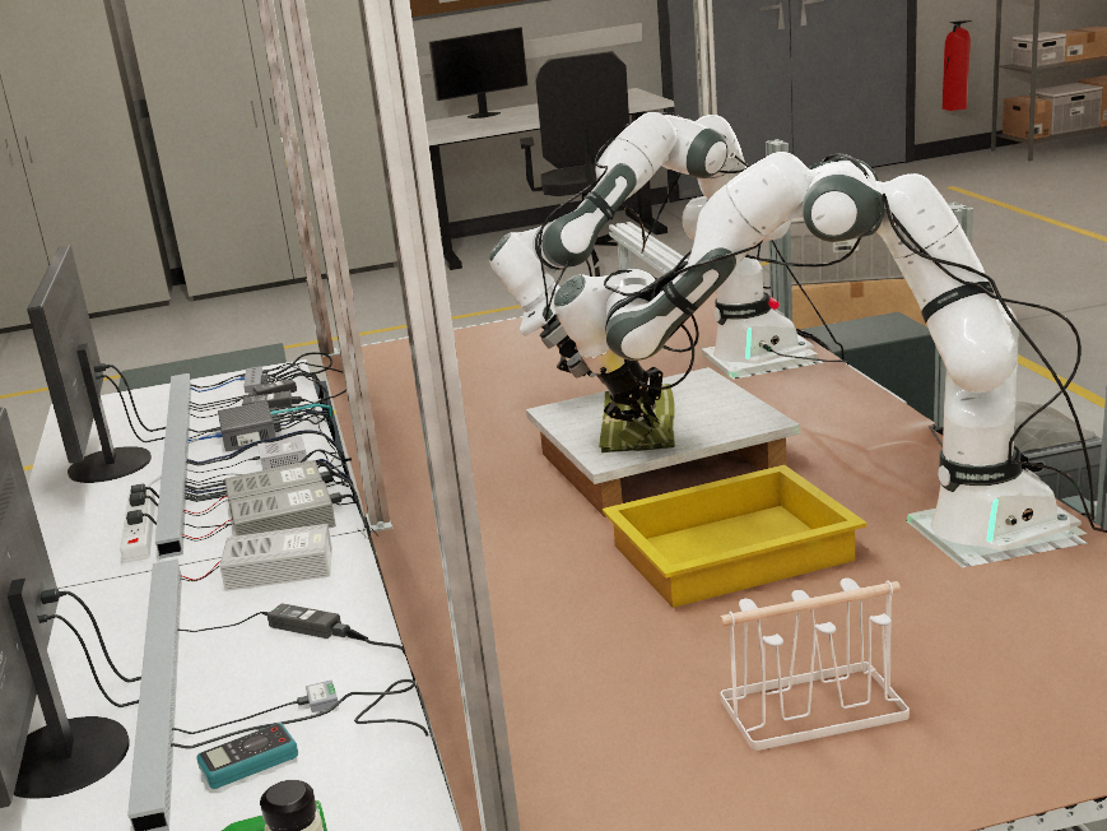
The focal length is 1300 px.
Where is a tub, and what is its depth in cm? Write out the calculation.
Pixel: (724, 541)
Edges: (628, 560), (844, 506)
Span in pixels = √((844 − 628)² + (560 − 506)²) = 223 px
True span ≈ 38.3 cm
Distance = focal length × true span / span in pixels = 1300 × 38.3 / 223 = 223.3 cm
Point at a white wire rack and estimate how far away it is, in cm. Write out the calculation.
Pixel: (800, 604)
Edges: (799, 590), (829, 735)
Span in pixels = √((829 − 799)² + (735 − 590)²) = 148 px
True span ≈ 20.3 cm
Distance = focal length × true span / span in pixels = 1300 × 20.3 / 148 = 178.3 cm
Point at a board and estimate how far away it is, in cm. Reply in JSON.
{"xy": [714, 397], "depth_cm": 272.4}
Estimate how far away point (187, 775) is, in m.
1.925
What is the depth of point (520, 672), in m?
2.050
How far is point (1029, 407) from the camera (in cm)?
342.2
